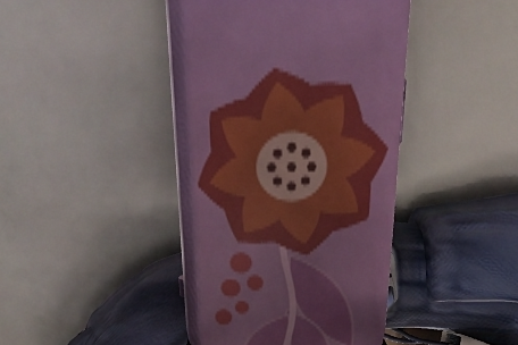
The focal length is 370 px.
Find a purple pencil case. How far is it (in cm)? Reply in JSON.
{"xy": [292, 33], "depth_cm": 11.6}
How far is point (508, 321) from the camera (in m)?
0.174
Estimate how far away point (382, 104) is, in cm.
12.0
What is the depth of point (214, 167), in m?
0.126
